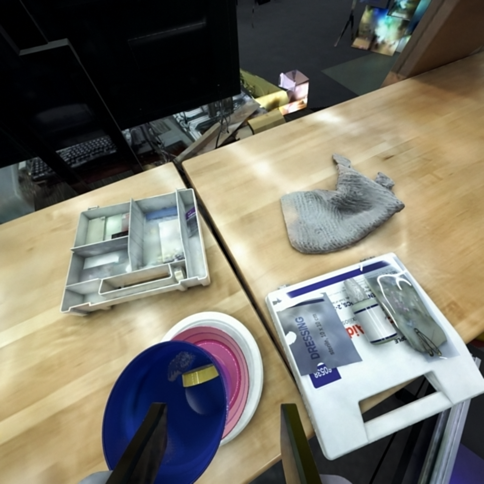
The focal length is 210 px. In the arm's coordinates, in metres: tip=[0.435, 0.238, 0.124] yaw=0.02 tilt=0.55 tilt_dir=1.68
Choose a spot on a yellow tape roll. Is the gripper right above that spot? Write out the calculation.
Yellow tape roll: pixel (193, 379)
Going straight down, the gripper lands at: (243, 381)
Offset right in the picture ≈ -0.057 m
Offset up in the picture ≈ 0.004 m
Picture right, in the arm's axes = (cos(yaw), sin(yaw)) = (cos(0.02), sin(0.02)) = (1.000, 0.020)
Picture up, in the arm's axes = (-sin(yaw), cos(yaw)) = (-0.020, 1.000)
Move = offset right × picture right + offset up × picture up = -0.057 × (1.000, 0.020) + 0.004 × (-0.020, 1.000) = (-0.057, 0.003) m
Target = tip + move = (0.435, 0.238) + (-0.057, 0.003) = (0.378, 0.241) m
Distance to move = √((-0.057)² + 0.003²) = 0.057 m
Lined up (within 0.02 m)? 0.057 ≥ 0.02, so no
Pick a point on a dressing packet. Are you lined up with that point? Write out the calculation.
Dressing packet: pixel (311, 320)
Going straight down, the gripper lands at: (243, 381)
Offset right in the picture ≈ 0.096 m
Offset up in the picture ≈ 0.073 m
Picture right, in the arm's axes = (cos(yaw), sin(yaw)) = (cos(0.02), sin(0.02)) = (1.000, 0.020)
Picture up, in the arm's axes = (-sin(yaw), cos(yaw)) = (-0.020, 1.000)
Move = offset right × picture right + offset up × picture up = 0.096 × (1.000, 0.020) + 0.073 × (-0.020, 1.000) = (0.095, 0.075) m
Target = tip + move = (0.435, 0.238) + (0.095, 0.075) = (0.530, 0.313) m
Distance to move = √(0.095² + 0.075²) = 0.121 m
Lined up (within 0.02 m)? 0.121 ≥ 0.02, so no
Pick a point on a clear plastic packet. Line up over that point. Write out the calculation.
Clear plastic packet: pixel (418, 314)
Going straight down, the gripper lands at: (243, 381)
Offset right in the picture ≈ 0.244 m
Offset up in the picture ≈ 0.078 m
Picture right, in the arm's axes = (cos(yaw), sin(yaw)) = (cos(0.02), sin(0.02)) = (1.000, 0.020)
Picture up, in the arm's axes = (-sin(yaw), cos(yaw)) = (-0.020, 1.000)
Move = offset right × picture right + offset up × picture up = 0.244 × (1.000, 0.020) + 0.078 × (-0.020, 1.000) = (0.242, 0.083) m
Target = tip + move = (0.435, 0.238) + (0.242, 0.083) = (0.677, 0.321) m
Distance to move = √(0.242² + 0.083²) = 0.256 m
Lined up before the move (within 0.02 m)? 0.256 ≥ 0.02, so no
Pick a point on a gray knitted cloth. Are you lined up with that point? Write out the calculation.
Gray knitted cloth: pixel (352, 209)
Going straight down, the gripper lands at: (243, 381)
Offset right in the picture ≈ 0.212 m
Offset up in the picture ≈ 0.276 m
Picture right, in the arm's axes = (cos(yaw), sin(yaw)) = (cos(0.02), sin(0.02)) = (1.000, 0.020)
Picture up, in the arm's axes = (-sin(yaw), cos(yaw)) = (-0.020, 1.000)
Move = offset right × picture right + offset up × picture up = 0.212 × (1.000, 0.020) + 0.276 × (-0.020, 1.000) = (0.206, 0.280) m
Target = tip + move = (0.435, 0.238) + (0.206, 0.280) = (0.641, 0.518) m
Distance to move = √(0.206² + 0.280²) = 0.348 m
Lined up (within 0.02 m)? 0.348 ≥ 0.02, so no
